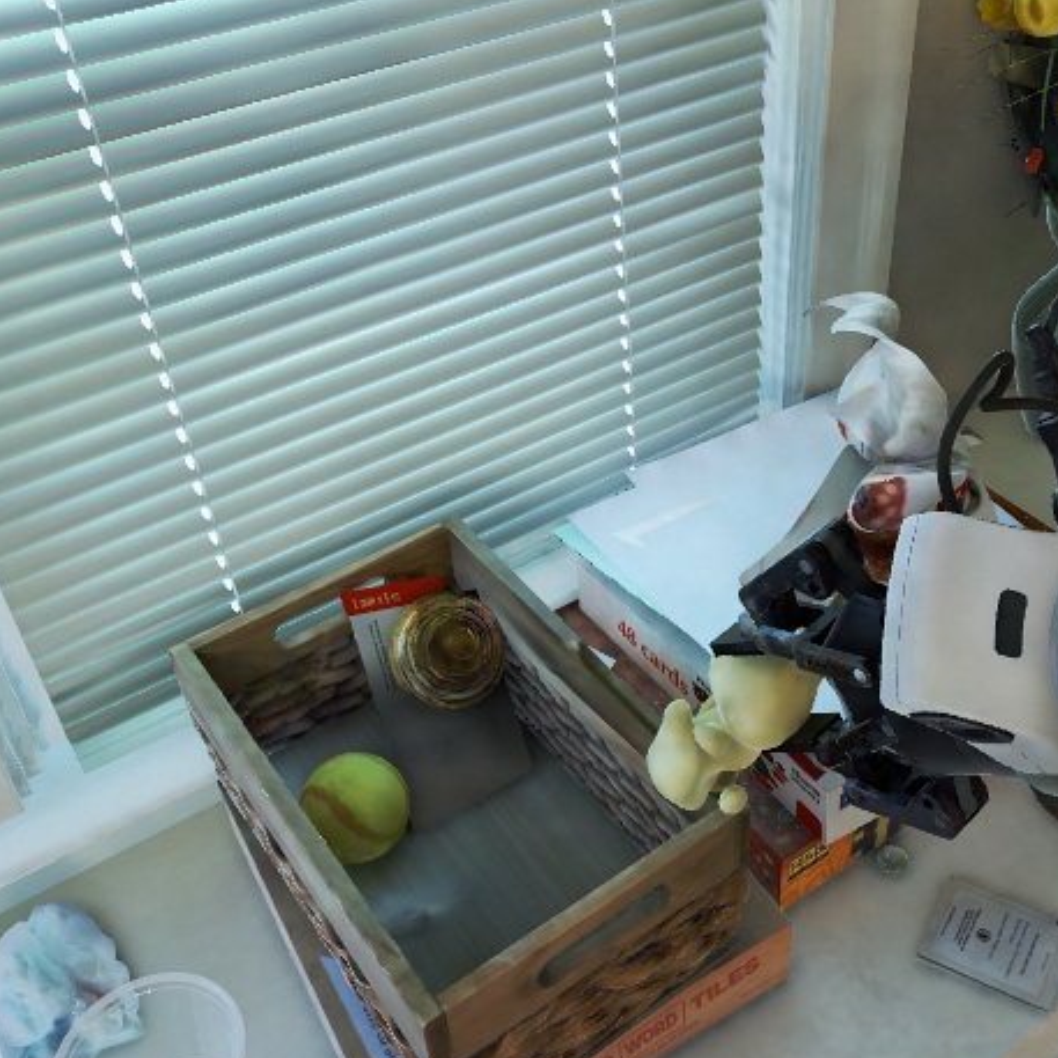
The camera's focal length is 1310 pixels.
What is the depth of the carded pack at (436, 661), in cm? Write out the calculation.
True size ≈ 14.1 cm
Endpoints: (411, 581), (479, 798)
Size in the image = √((479 − 411)² + (798 − 581)²) = 227 px
Distance = focal length × true size / size in the image = 1310 × 14.1 / 227 = 81.4 cm
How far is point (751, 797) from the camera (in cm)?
82.2
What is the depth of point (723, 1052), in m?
0.750
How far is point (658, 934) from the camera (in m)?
0.663
